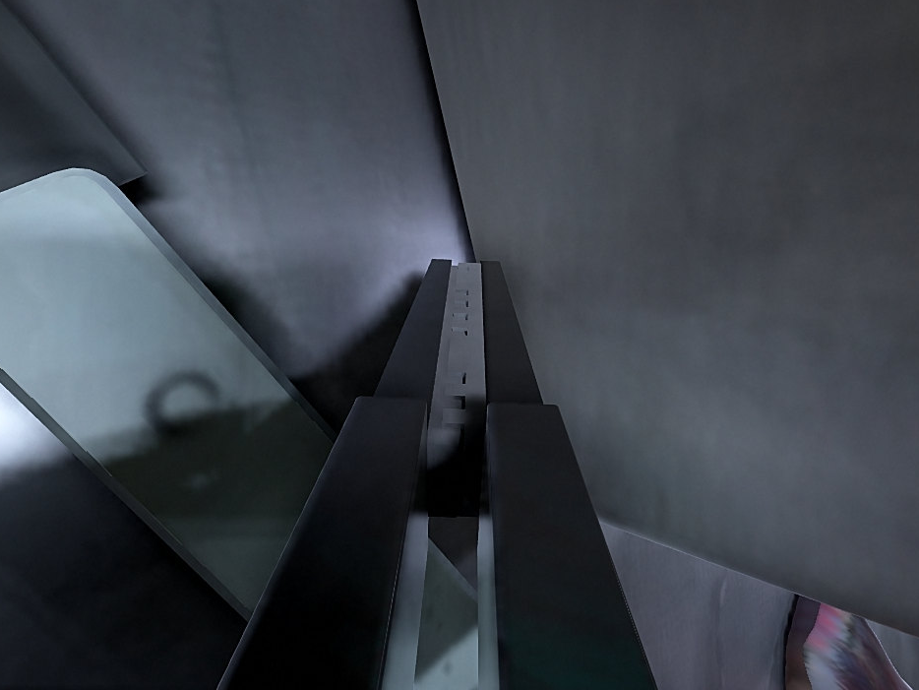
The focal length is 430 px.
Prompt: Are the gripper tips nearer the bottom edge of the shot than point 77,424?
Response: no

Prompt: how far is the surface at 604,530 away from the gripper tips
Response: 8.3 cm

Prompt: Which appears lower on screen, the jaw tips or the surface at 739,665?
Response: the surface at 739,665

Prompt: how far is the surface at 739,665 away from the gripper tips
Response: 17.4 cm

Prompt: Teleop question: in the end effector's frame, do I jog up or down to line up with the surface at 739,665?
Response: down

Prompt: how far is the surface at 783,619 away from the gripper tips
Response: 20.5 cm

